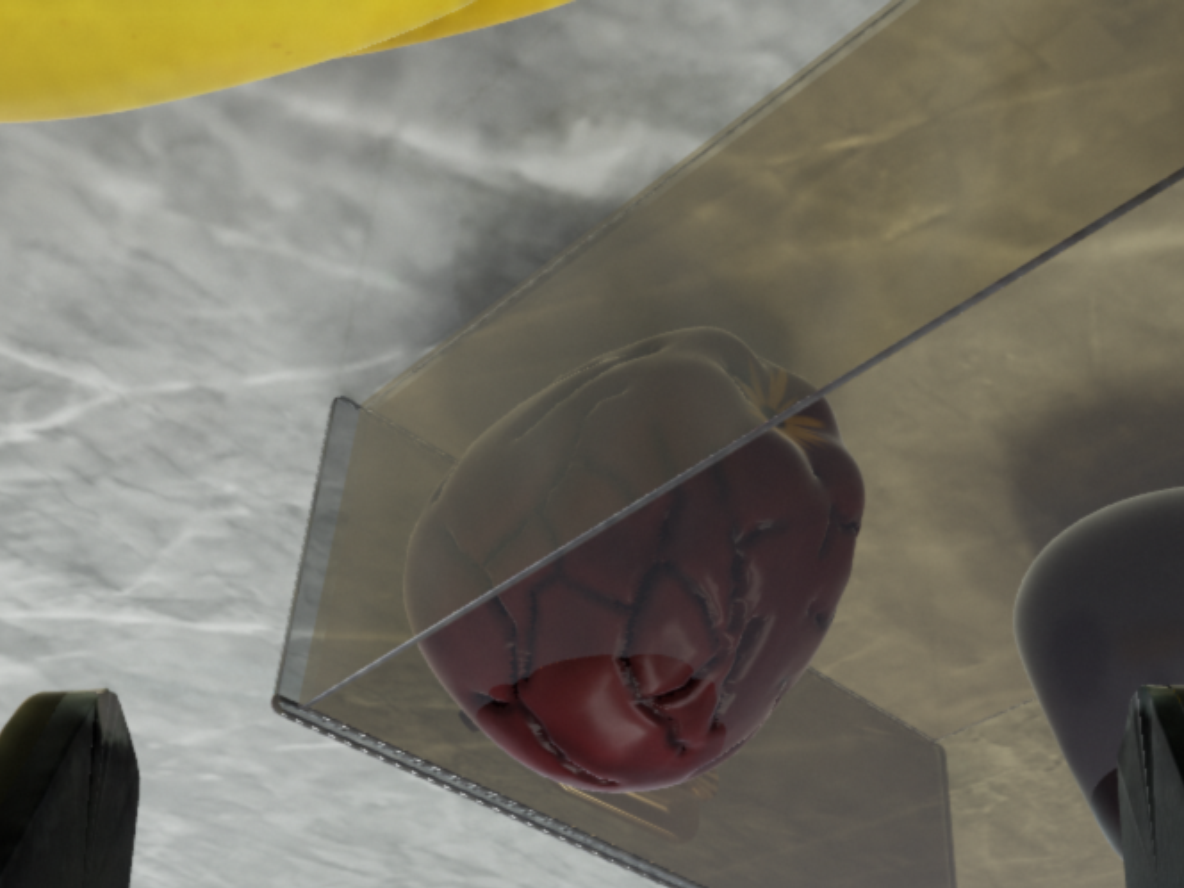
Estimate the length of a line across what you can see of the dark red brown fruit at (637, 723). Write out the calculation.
Real span ≈ 3.6 cm
Edge pixels: (480, 723), (723, 723)
Apparent span = 723 − 480 = 243 px
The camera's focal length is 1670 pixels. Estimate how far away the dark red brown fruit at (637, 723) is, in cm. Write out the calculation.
Depth = focal length × real span ÷ apparent span = 1670 × 3.6 ÷ 243 = 24.7 cm
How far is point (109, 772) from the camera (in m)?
0.14
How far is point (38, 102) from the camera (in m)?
0.14
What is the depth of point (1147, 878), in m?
0.14
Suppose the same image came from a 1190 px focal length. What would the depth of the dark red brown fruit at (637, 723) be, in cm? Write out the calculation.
Depth = focal length × real span ÷ apparent span = 1190 × 3.6 ÷ 243 = 17.6 cm
